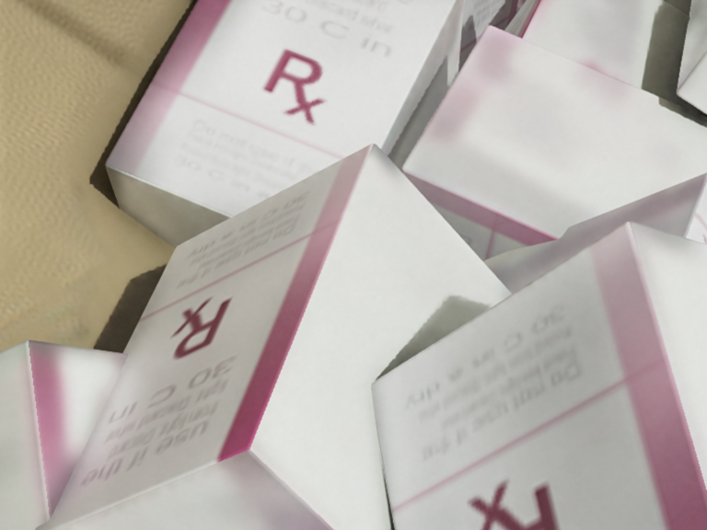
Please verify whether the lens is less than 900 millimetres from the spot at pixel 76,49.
yes
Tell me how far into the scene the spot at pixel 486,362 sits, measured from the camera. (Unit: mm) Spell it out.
three hundred fifty-one millimetres
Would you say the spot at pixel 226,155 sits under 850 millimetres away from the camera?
yes
